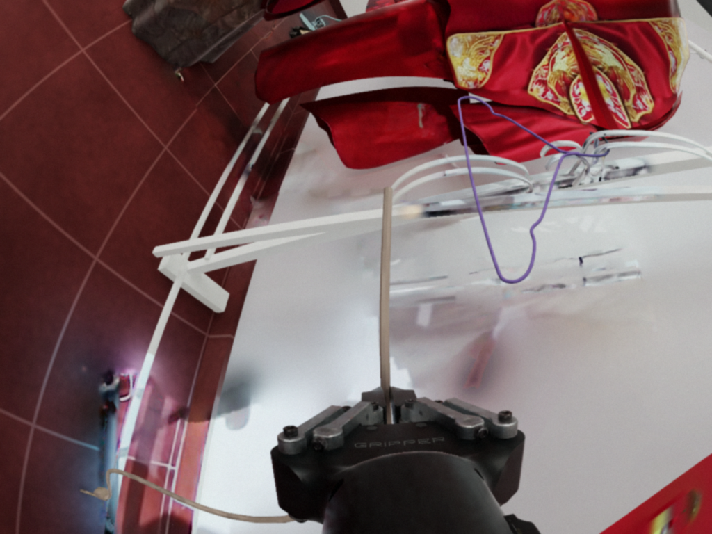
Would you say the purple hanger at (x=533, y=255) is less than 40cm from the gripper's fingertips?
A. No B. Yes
B
